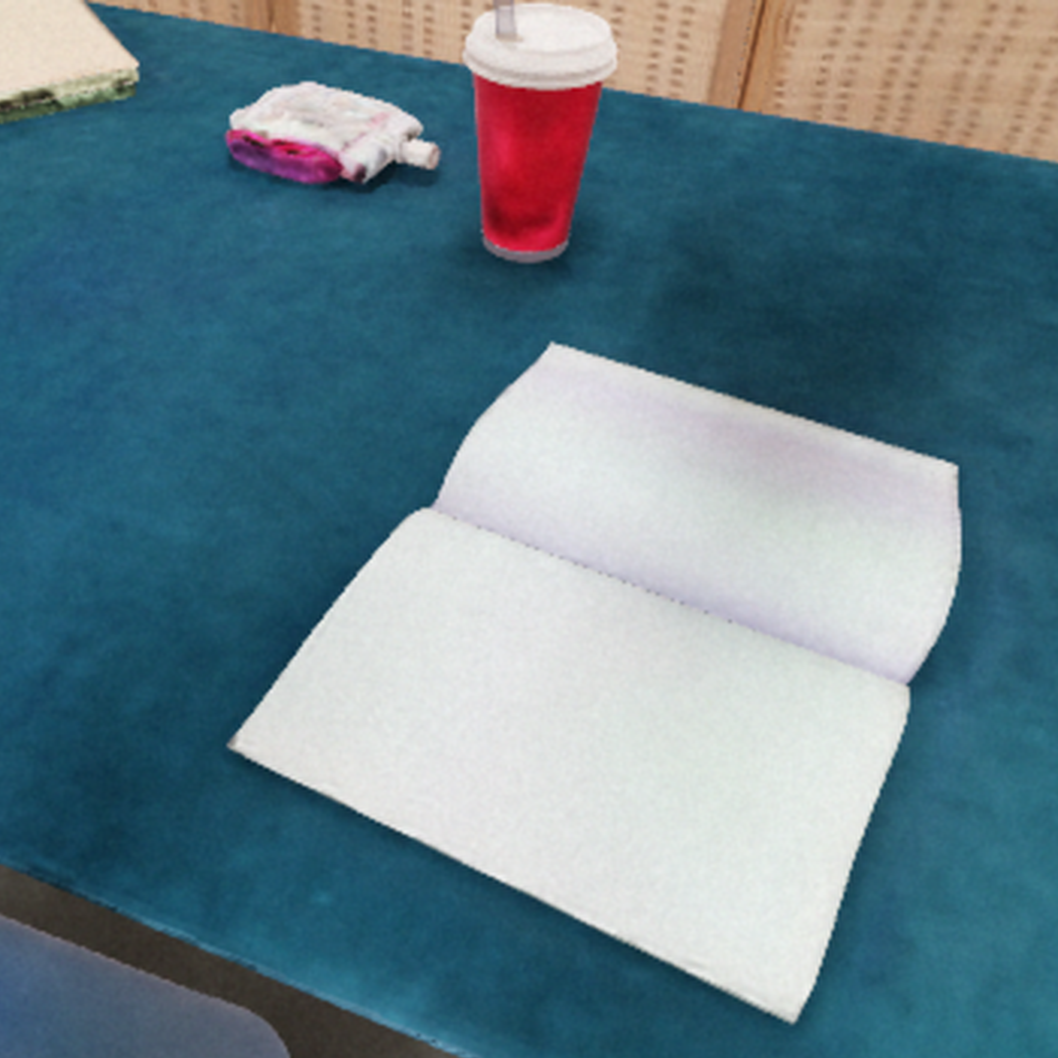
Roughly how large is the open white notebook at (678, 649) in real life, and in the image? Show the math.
Actual size ≈ 20.6 cm
Edge pixels: (408, 517), (894, 755)
Size in pixels = √((894 - 408)² + (755 - 517)²) = 541 px
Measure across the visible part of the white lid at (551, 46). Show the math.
Actual size ≈ 7.8 cm
Edge pixels: (466, 46), (616, 46)
Size in pixels = 616 - 466 = 150 px
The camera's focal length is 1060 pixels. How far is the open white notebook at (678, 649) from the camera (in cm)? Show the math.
Depth = focal length · actual size / size in pixels = 1060 · 20.6 / 541 = 40.4 cm
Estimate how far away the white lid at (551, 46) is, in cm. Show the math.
Depth = focal length · actual size / size in pixels = 1060 · 7.8 / 150 = 55.1 cm
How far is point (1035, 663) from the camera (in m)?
0.417
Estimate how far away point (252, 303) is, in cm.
59.6
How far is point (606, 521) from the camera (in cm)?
44.8
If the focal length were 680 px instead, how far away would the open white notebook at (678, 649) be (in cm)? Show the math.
Depth = focal length · actual size / size in pixels = 680 · 20.6 / 541 = 25.9 cm
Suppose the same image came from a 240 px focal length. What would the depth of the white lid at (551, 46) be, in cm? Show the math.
Depth = focal length · actual size / size in pixels = 240 · 7.8 / 150 = 12.5 cm
